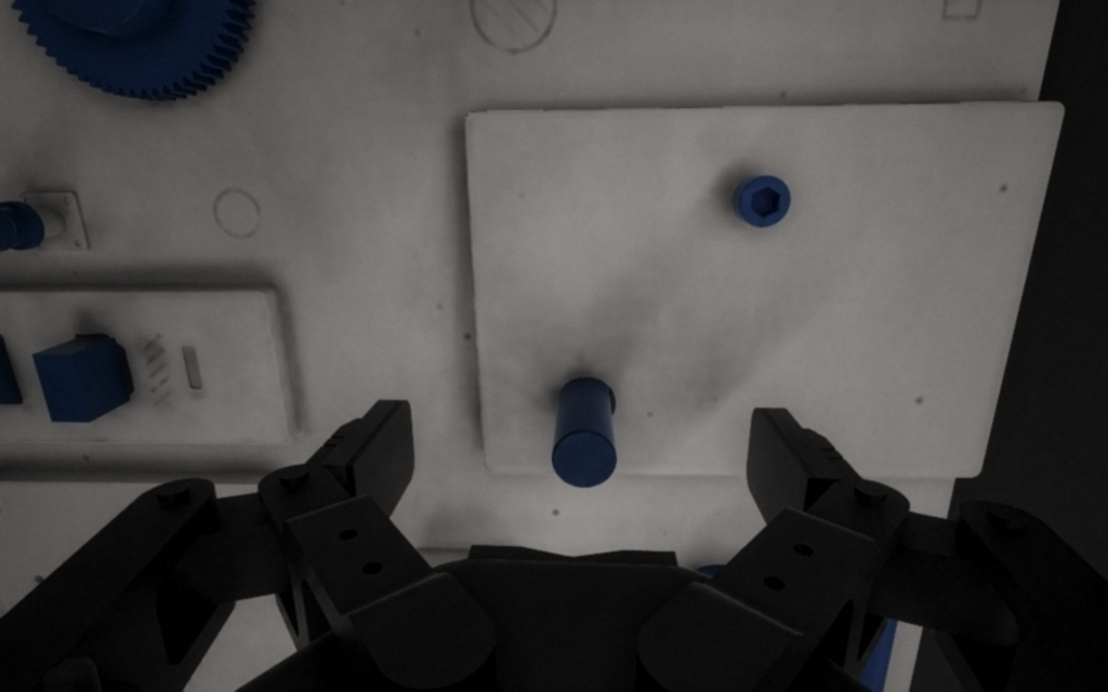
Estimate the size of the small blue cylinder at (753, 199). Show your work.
Physical span ~ 1.4 cm
Edge pixels: (732, 195), (789, 206)
Span in the image = sqrt((789 - 732)**2 + (206 - 195)**2) = 58 px
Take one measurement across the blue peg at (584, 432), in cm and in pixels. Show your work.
Physical span ~ 1.5 cm
Edge pixels: (554, 432), (613, 432)
Span in the image = 613 - 554 = 59 px
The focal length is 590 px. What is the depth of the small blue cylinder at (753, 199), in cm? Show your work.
Distance = focal length * physical span / span in the image = 590 * 1.4 / 58 = 14.2 cm
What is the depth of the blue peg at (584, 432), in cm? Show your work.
Distance = focal length * physical span / span in the image = 590 * 1.5 / 59 = 15.0 cm
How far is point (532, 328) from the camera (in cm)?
17.0
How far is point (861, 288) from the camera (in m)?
0.162
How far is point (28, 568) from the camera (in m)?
0.210
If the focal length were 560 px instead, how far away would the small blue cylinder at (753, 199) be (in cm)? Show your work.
Distance = focal length * physical span / span in the image = 560 * 1.4 / 58 = 13.5 cm
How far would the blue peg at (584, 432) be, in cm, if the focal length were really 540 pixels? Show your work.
Distance = focal length * physical span / span in the image = 540 * 1.5 / 59 = 13.7 cm
